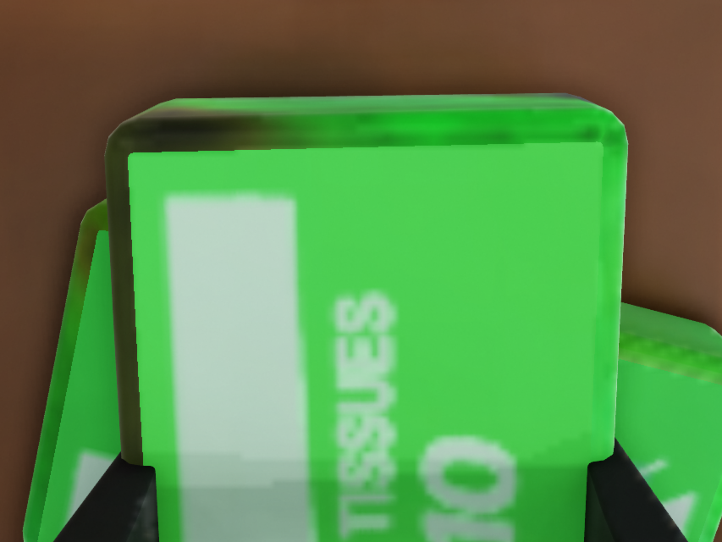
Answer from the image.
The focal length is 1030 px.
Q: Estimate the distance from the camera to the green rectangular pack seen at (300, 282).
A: 94 millimetres
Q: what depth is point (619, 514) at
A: 90 millimetres
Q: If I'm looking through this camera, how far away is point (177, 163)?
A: 92 millimetres
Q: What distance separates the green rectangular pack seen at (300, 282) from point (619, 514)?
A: 35 millimetres
